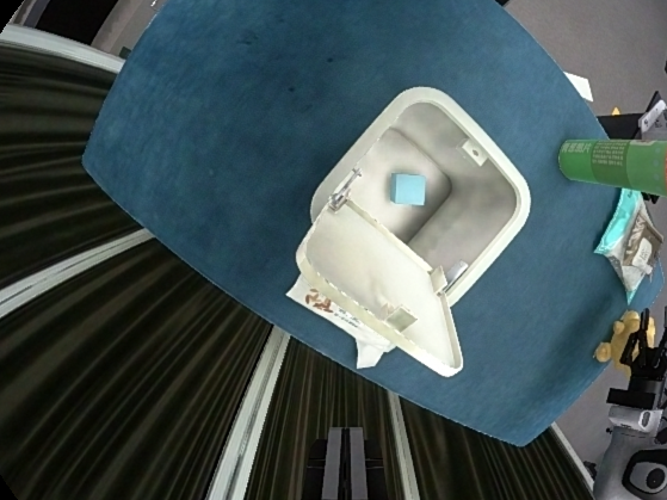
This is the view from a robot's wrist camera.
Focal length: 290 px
The white bin at <470, 222> and the light blue cube at <415, 193> are 7.7 centimetres apart.
The camera is separated from the spot at <343, 352> by 43.0 centimetres.
The range from the camera to the spot at <372, 446> is 9.2 centimetres.
The depth of the green snack can at <601, 159> is 23.5 centimetres.
The photo places the spot at <343, 119> at a depth of 33.4 centimetres.
The camera is separated from the spot at <439, 356> by 15.1 centimetres.
The distance from the spot at <343, 352> to the green snack can at <601, 159> is 47.3 centimetres.
